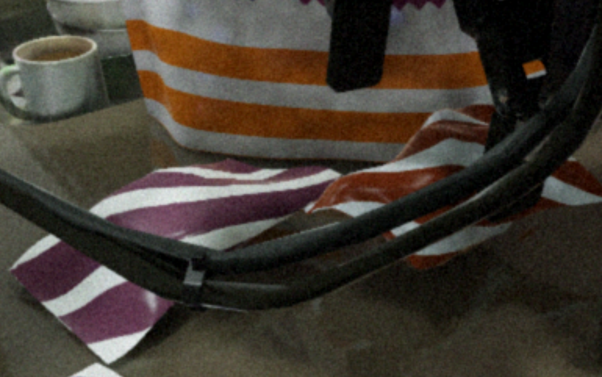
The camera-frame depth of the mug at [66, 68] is 98.4 cm.
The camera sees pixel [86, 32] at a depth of 106.6 cm.
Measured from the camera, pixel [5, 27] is 121.4 cm away.
